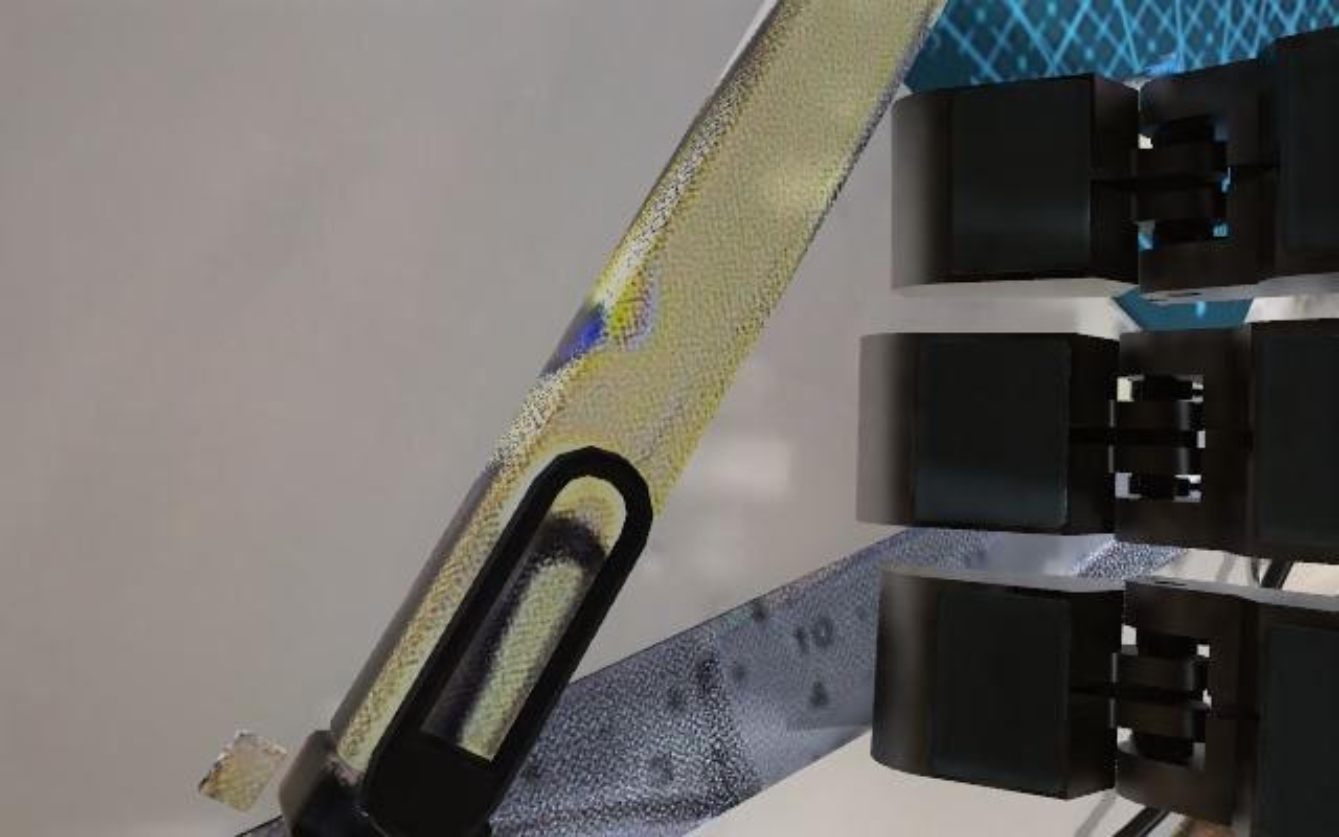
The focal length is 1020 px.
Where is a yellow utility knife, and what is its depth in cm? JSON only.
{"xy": [425, 706], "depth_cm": 10.0}
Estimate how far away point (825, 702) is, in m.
0.143
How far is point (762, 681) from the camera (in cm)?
13.8
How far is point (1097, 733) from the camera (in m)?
0.122
